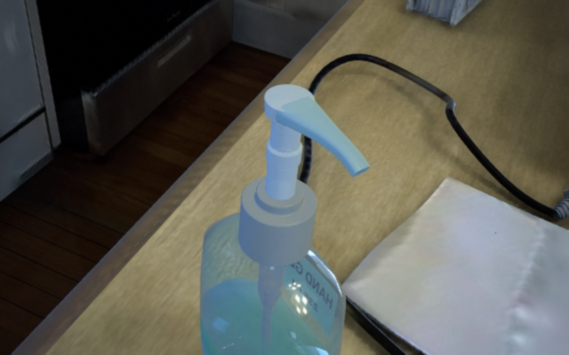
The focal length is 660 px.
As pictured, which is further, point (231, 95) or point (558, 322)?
point (231, 95)

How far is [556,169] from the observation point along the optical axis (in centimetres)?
47.6

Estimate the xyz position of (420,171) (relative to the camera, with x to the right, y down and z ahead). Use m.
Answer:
(0.096, -0.004, 0.461)

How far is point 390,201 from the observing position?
1.426 feet

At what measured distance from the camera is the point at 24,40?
148.3 centimetres

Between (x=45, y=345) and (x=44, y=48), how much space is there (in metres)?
1.442

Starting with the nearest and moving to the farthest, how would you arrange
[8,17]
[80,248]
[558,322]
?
[558,322], [8,17], [80,248]

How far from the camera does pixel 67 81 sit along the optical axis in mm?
1668

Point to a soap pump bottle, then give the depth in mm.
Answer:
(264, 299), 238 mm

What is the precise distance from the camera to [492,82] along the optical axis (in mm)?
562

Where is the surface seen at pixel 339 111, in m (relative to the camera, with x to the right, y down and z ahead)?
(0.042, -0.051, 0.510)

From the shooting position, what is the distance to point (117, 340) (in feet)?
1.104

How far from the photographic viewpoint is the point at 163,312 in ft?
1.154

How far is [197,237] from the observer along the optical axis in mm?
396

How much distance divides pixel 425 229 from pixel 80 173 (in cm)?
151.8

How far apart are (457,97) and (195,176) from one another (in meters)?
0.234

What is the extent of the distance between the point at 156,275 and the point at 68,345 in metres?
0.061

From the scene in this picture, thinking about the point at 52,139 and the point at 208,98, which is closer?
the point at 52,139
